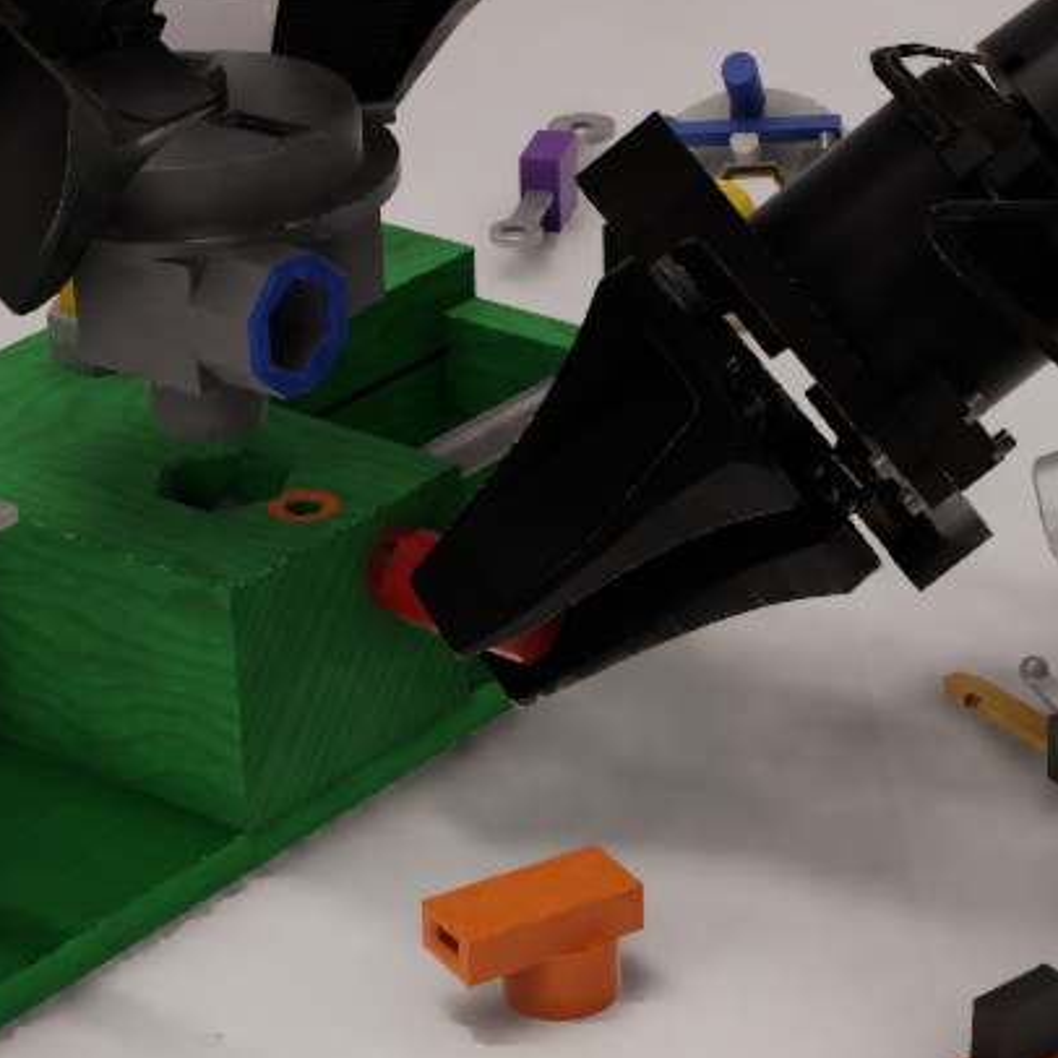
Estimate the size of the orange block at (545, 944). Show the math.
Physical size ≈ 3.8 cm
Edges: (455, 974), (643, 913)
Apparent size = √((643 − 455)² + (974 − 913)²) = 198 px
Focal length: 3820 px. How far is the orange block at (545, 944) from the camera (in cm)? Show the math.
Depth = focal length × physical size ÷ apparent size = 3820 × 3.8 ÷ 198 = 73.3 cm
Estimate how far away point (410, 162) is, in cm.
107.9
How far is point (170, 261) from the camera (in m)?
0.69
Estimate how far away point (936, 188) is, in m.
0.69
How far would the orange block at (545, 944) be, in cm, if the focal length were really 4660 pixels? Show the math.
Depth = focal length × physical size ÷ apparent size = 4660 × 3.8 ÷ 198 = 89.4 cm
